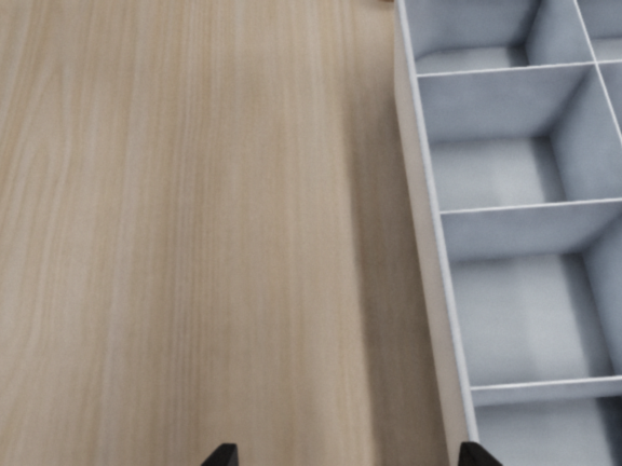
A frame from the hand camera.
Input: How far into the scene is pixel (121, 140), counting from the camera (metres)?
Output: ~0.289 metres
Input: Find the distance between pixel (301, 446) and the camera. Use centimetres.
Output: ~22.7 centimetres
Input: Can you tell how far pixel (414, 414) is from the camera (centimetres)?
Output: ~23.0 centimetres
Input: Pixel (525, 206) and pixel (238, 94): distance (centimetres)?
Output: ~16.4 centimetres
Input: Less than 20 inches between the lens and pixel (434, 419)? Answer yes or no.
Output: Yes
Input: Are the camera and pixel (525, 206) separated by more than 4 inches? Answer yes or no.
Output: Yes
